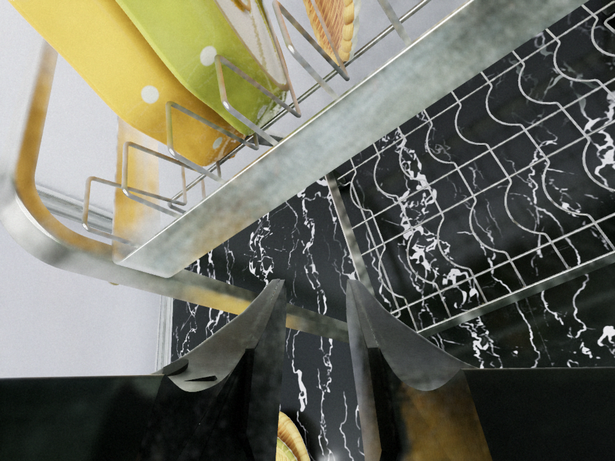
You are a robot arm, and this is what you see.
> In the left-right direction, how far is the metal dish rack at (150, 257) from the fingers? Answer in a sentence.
The left-right offset of the metal dish rack with respect to the end effector is 8.0 cm left.
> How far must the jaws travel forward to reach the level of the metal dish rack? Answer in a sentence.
The approach depth from the fingertips to the metal dish rack is about 3.6 cm.
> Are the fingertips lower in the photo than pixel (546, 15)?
Yes.
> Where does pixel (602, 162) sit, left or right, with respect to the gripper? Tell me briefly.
To reach pixel (602, 162), the hand has to go right.
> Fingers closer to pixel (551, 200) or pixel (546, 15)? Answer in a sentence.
Of pixel (546, 15) and pixel (551, 200), the fingers are closer to pixel (546, 15).
